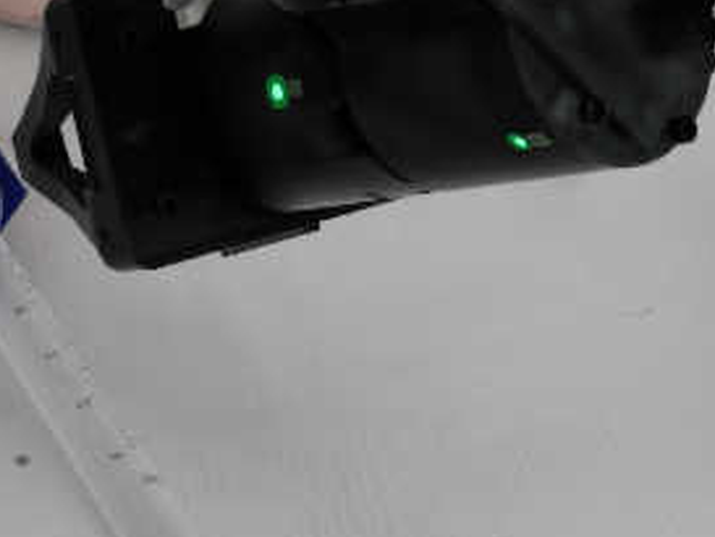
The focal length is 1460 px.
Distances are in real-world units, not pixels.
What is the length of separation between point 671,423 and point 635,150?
26.3 cm

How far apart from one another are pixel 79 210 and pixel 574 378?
219 millimetres

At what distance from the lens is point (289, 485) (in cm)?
45.7

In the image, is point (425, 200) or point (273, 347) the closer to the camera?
point (273, 347)

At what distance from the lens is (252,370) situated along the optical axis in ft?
1.625

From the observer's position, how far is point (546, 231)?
594 mm

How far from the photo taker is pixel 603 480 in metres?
0.486

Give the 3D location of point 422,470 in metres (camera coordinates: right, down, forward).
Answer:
(0.021, 0.065, 0.473)

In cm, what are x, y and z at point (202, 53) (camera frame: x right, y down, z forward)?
(-3.5, -4.8, 32.5)

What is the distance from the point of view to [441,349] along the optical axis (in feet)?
1.715

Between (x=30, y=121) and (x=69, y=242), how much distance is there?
0.139 meters

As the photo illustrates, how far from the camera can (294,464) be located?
464 mm

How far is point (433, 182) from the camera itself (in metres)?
0.296

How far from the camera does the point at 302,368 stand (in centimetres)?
50.1

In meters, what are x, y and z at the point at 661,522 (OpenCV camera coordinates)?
(0.097, 0.081, 0.476)

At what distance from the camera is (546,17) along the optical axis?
0.828ft

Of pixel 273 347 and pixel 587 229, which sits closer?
pixel 273 347

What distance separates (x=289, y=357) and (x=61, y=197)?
0.136 metres

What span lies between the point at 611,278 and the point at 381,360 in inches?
4.52

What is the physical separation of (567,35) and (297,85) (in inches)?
2.56
